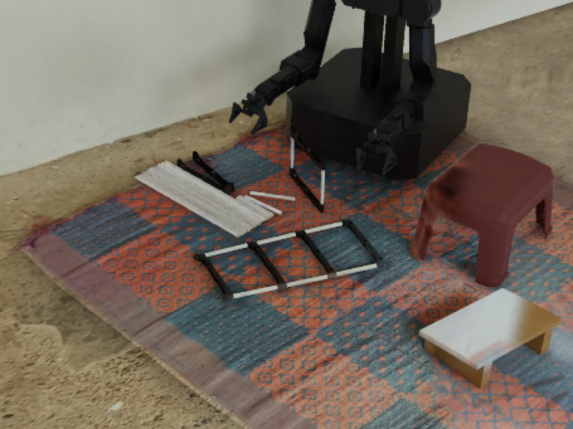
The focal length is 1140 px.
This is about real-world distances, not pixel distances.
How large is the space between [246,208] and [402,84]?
897 mm

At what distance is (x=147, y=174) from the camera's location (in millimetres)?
4507

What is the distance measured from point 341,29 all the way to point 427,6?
103.8 cm

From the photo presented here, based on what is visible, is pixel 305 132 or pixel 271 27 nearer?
pixel 305 132

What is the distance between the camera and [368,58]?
458.2cm

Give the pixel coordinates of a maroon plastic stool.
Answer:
(479, 184)

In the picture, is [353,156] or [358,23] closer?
[353,156]

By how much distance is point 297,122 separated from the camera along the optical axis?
459.0 cm

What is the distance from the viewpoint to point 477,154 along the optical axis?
4.134 meters

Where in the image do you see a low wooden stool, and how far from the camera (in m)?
(508,315), 3.666 m

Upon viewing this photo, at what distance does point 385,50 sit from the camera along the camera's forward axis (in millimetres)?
4520

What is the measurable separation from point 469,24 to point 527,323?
95.30 inches

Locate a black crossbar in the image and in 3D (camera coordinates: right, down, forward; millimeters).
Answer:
(202, 178), at (-333, -144, 4480)

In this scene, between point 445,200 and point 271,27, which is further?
point 271,27

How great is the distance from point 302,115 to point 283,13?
0.613 metres

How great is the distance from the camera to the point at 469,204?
387.7 centimetres

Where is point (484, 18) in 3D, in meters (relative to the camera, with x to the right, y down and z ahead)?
(0.993, -0.987, 5.702)

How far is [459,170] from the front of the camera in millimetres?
4038

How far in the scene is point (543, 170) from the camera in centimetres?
405.2

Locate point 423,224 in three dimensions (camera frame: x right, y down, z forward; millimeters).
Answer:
(487, 36, 4028)
